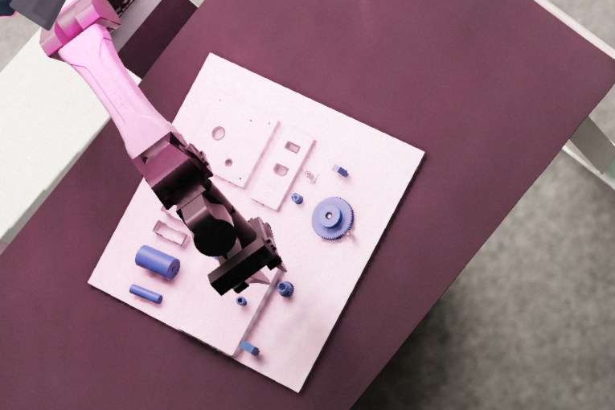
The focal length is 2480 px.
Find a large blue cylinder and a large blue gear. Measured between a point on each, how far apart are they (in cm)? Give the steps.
Large blue cylinder: pixel (165, 268), depth ≈ 355.8 cm
Large blue gear: pixel (334, 206), depth ≈ 350.6 cm
Gap in the image plane ≈ 26.0 cm
Depth gap = 355.8 - 350.6 = 5.2 cm
Total distance = √(gap in the image plane² + depth gap²) = √(26.0² + 5.2²) = 26.5 cm
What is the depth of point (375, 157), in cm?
352.5
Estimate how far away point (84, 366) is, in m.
3.607
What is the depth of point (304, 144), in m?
3.558
